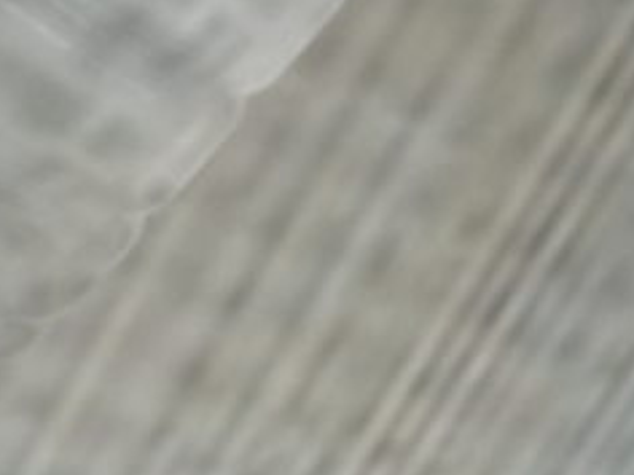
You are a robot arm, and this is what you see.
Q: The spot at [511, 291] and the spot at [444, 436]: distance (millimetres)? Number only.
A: 23
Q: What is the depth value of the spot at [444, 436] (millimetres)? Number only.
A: 315
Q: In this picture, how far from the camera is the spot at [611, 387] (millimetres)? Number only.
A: 319
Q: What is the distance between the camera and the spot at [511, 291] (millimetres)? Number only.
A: 306
